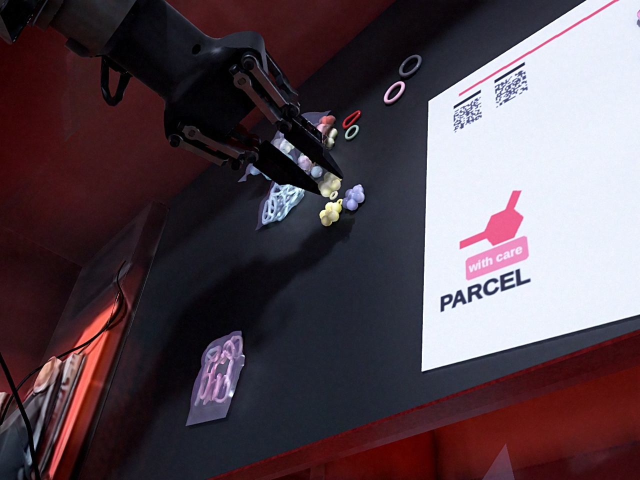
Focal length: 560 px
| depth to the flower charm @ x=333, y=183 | 41.7 cm |
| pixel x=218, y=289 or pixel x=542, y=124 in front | Pixel x=542, y=124 |
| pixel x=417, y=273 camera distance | 36.6 cm |
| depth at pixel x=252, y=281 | 53.5 cm |
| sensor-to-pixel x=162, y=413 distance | 53.3 cm |
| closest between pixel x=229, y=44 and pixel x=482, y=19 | Pixel x=229, y=44 |
